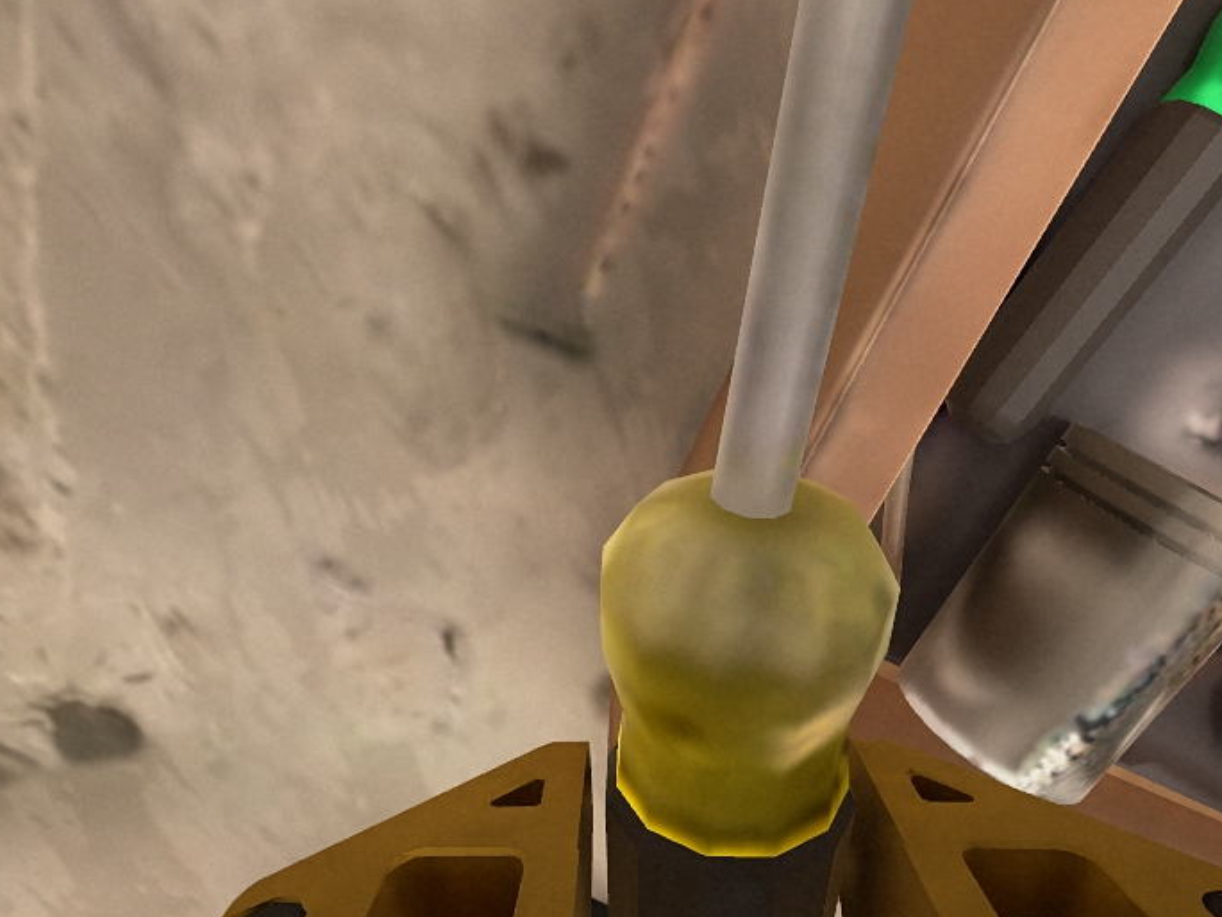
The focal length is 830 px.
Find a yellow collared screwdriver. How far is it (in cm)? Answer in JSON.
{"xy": [697, 621], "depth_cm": 5.8}
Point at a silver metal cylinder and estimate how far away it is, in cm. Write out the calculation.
Location: (1044, 701)
Edges: (985, 772), (1191, 481)
Size in pixels = sqrt((1191 - 985)^2 + (772 - 481)^2) = 357 px
Physical size ≈ 7.8 cm
Depth = focal length * physical size / size in pixels = 830 * 7.8 / 357 = 18.1 cm
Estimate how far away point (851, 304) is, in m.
0.16
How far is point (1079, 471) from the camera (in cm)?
18.7
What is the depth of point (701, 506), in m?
0.06
